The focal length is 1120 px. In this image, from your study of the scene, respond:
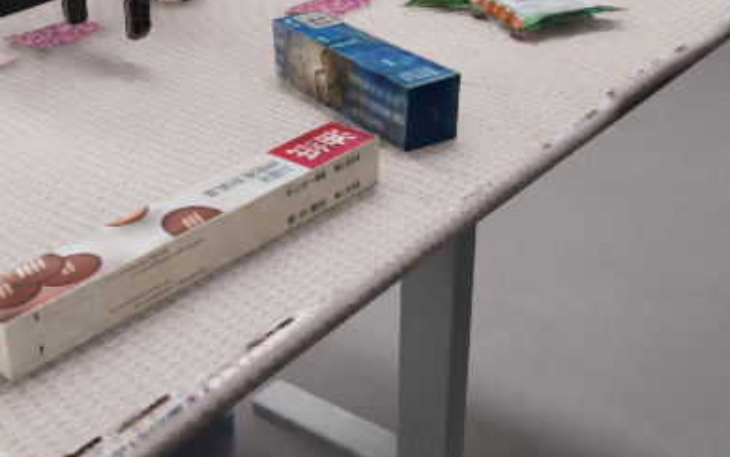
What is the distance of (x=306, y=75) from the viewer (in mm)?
912

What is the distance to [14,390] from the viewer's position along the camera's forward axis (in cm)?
56.4

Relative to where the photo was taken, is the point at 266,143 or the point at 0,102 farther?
the point at 0,102

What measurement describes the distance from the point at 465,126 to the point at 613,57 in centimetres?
21.0

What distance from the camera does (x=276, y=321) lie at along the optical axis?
2.051 feet

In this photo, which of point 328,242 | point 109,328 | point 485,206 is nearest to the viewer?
point 109,328

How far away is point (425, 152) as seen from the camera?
0.83 meters

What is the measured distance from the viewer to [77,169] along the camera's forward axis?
79.7 cm

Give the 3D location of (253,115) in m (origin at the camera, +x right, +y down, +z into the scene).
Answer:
(-0.089, -0.091, 0.888)

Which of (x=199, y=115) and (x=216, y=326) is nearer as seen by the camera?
(x=216, y=326)

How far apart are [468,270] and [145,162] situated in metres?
0.68

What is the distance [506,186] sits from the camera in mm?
791

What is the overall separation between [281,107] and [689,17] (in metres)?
0.44

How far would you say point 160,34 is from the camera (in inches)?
41.96

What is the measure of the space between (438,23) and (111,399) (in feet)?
2.09

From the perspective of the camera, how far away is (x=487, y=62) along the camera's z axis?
99.4cm

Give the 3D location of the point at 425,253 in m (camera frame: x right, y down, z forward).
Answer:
(0.038, 0.016, 0.714)
